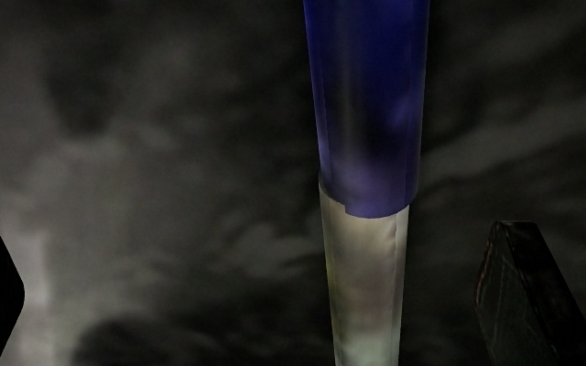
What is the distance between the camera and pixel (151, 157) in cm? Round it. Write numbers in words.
eleven centimetres

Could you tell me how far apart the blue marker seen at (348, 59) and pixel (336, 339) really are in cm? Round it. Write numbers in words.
eight centimetres

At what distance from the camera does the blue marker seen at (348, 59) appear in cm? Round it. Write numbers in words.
eight centimetres

